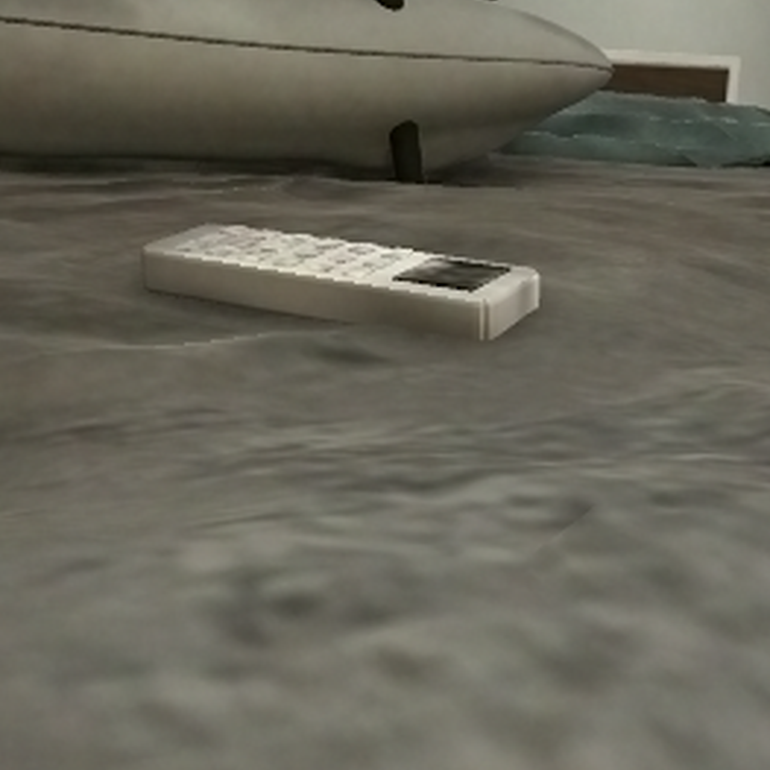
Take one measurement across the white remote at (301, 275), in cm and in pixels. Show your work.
True size ≈ 14.3 cm
Edge pixels: (140, 253), (535, 309)
Size in the image = √((535 − 140)² + (309 − 253)²) = 399 px
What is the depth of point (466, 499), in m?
0.27
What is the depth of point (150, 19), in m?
0.75
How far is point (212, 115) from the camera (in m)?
0.79
